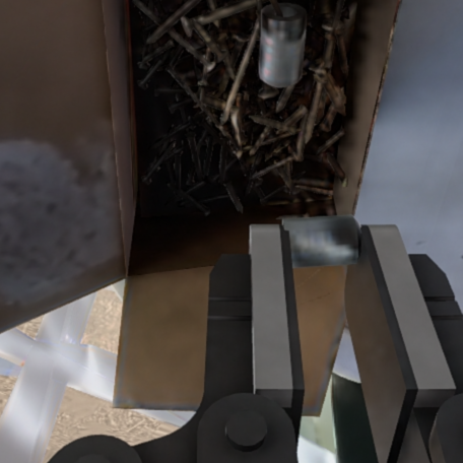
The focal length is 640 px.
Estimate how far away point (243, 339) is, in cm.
9.7
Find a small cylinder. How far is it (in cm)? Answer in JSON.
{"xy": [285, 47], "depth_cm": 14.4}
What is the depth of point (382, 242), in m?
0.11
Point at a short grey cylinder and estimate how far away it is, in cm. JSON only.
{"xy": [314, 241], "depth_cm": 11.1}
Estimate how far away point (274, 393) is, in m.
0.09
